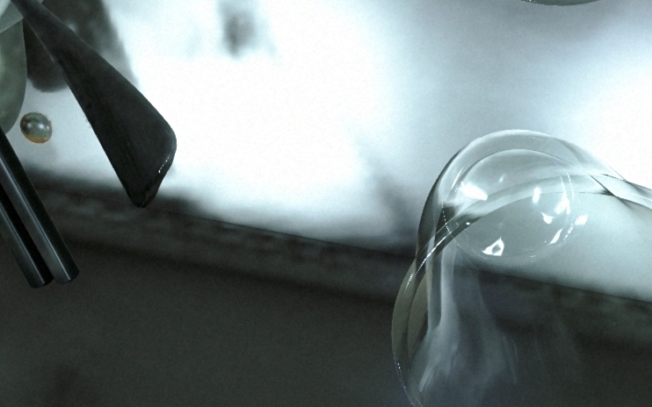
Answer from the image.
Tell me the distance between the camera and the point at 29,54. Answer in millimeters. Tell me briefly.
305 millimetres or so.
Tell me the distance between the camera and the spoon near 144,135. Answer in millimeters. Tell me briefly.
176 millimetres or so.
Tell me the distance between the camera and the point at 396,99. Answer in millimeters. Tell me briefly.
297 millimetres or so.
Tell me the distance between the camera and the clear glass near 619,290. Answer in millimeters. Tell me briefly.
254 millimetres or so.
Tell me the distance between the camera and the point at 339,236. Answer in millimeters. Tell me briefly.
317 millimetres or so.
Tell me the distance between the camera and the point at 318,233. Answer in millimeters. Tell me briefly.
317 millimetres or so.
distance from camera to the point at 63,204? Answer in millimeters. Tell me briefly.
Close to 324 millimetres.
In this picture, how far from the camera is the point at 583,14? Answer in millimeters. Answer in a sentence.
Its depth is about 281 millimetres.
